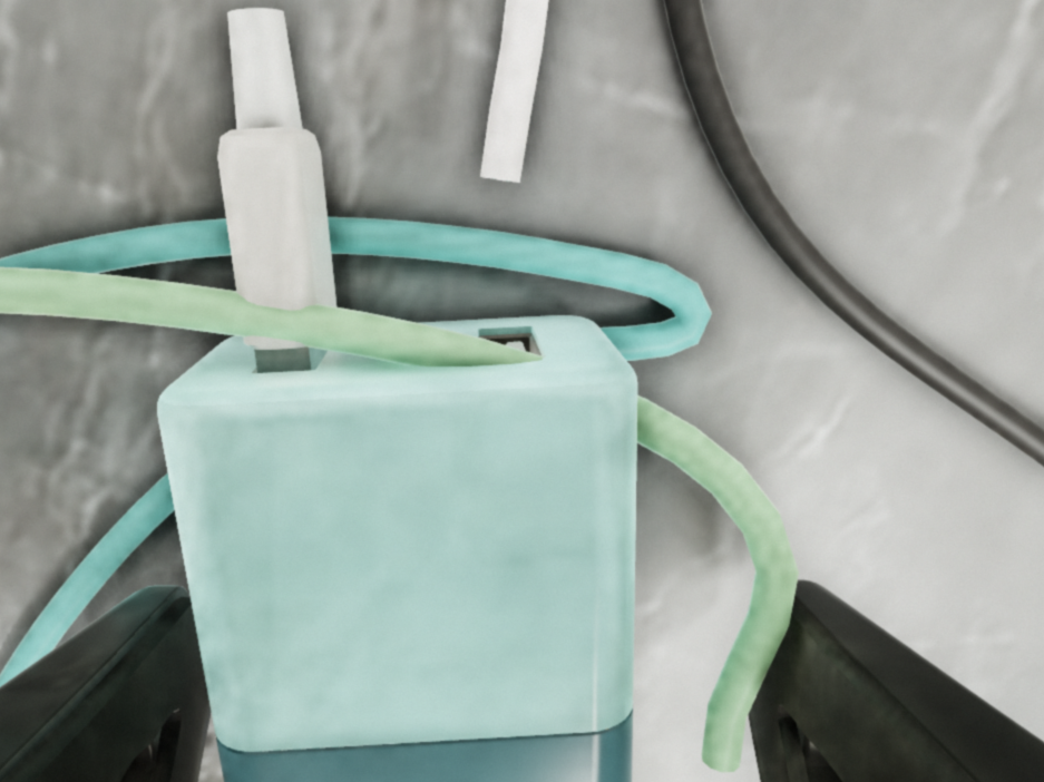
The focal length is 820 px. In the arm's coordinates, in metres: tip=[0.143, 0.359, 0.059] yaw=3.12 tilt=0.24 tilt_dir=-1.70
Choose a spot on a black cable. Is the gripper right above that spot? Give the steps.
Black cable: at (800, 258)
Going straight down, the gripper lands at: (473, 587)
Gap right in the picture ≈ 0.033 m
Gap up in the picture ≈ 0.039 m
Picture right, in the arm's axes = (cos(yaw), sin(yaw)) = (cos(3.12), sin(3.12)) = (-1.000, 0.022)
Picture up, in the arm's axes = (-sin(yaw), cos(yaw)) = (-0.022, -1.000)
Move = gap right · picture right + gap up · picture up = 0.033 · (-1.000, 0.022) + 0.039 · (-0.022, -1.000) = (-0.034, -0.038) m
Target = tip + move = (0.143, 0.359) + (-0.034, -0.038) = (0.109, 0.321) m
Distance to move = √((-0.034)² + (-0.038)²) = 0.051 m
Lined up (within 0.02 m)? 0.051 ≥ 0.02, so no
